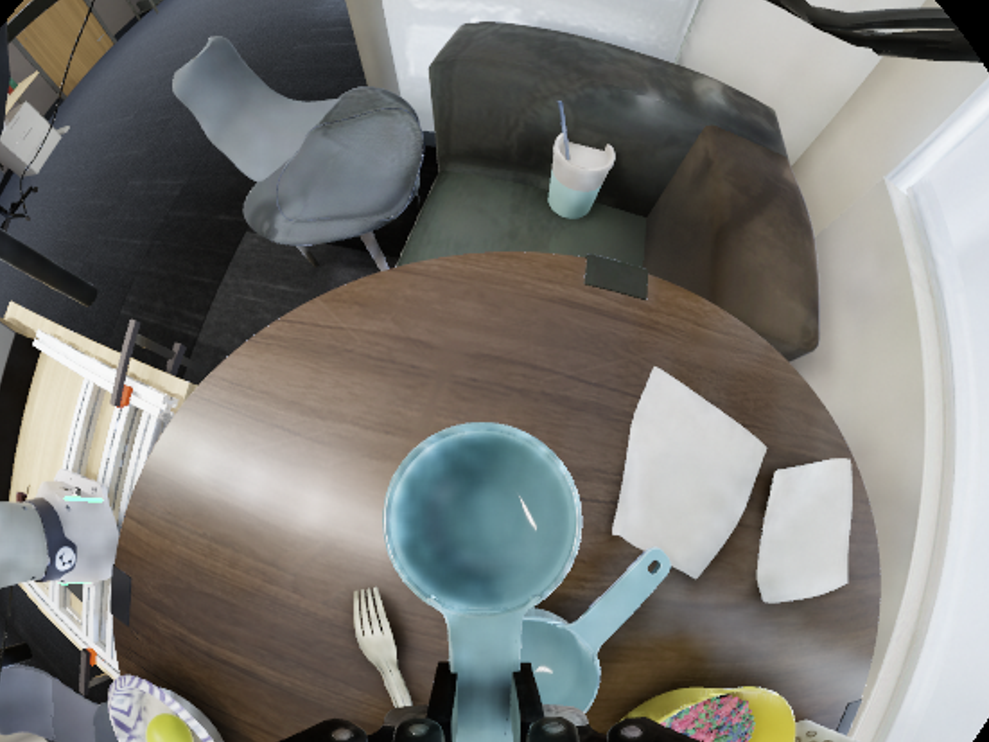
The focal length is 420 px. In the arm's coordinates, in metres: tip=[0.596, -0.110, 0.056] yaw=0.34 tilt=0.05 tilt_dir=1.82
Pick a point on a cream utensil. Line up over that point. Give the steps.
Cream utensil: at (385, 649)
Going straight down, the gripper lands at: (480, 586)
Gap right in the image ≈ -0.063 m
Gap up in the image ≈ -0.044 m
Image right, in the arm's axes = (cos(yaw), sin(yaw)) = (cos(0.34), sin(0.34)) = (0.943, 0.333)
Image up, in the arm's axes = (-sin(yaw), cos(yaw)) = (-0.333, 0.943)
Move = gap right * image right + gap up * image up = -0.063 * (0.943, 0.333) + (-0.044) * (-0.333, 0.943) = (-0.045, -0.062) m
Goal = tip + move = (0.596, -0.110) + (-0.045, -0.062) = (0.551, -0.172) m
Length of the move = sqrt((-0.045)^2 + (-0.062)^2) = 0.077 m
Already lined up (within 0.02 m)? 0.077 >= 0.02, so no
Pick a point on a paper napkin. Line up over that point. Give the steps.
Paper napkin: at (803, 529)
Going straight down, the gripper lands at: (480, 586)
Gap right in the image ≈ 0.274 m
Gap up in the image ≈ 0.016 m
Image right, in the arm's axes = (cos(yaw), sin(yaw)) = (cos(0.34), sin(0.34)) = (0.943, 0.333)
Image up, in the arm's axes = (-sin(yaw), cos(yaw)) = (-0.333, 0.943)
Move = gap right * image right + gap up * image up = 0.274 * (0.943, 0.333) + 0.016 * (-0.333, 0.943) = (0.253, 0.106) m
Goal = tip + move = (0.596, -0.110) + (0.253, 0.106) = (0.849, -0.004) m
Length of the move = sqrt(0.253^2 + 0.106^2) = 0.274 m
Already lined up (within 0.02 m)? 0.274 >= 0.02, so no
